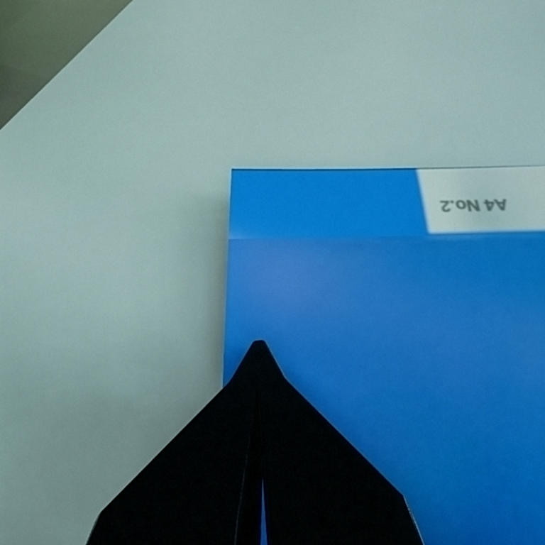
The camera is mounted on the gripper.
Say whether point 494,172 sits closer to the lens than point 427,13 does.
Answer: Yes.
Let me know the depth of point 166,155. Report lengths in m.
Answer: Around 0.192 m.
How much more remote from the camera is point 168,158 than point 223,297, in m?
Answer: Around 0.033 m.
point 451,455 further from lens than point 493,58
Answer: No.
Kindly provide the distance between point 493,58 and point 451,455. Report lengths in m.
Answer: Around 0.289 m.
